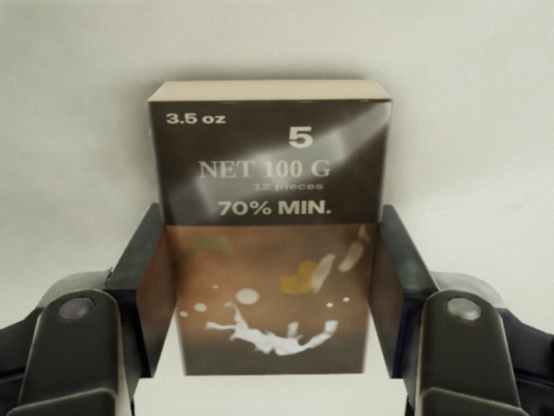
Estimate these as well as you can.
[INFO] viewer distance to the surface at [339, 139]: 0.09 m
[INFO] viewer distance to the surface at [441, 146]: 0.12 m
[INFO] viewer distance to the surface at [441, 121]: 0.11 m
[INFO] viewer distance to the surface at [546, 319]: 0.14 m
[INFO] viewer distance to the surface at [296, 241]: 0.10 m
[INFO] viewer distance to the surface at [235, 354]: 0.12 m
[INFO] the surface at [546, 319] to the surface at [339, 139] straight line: 0.10 m
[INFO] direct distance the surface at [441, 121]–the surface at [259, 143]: 0.05 m
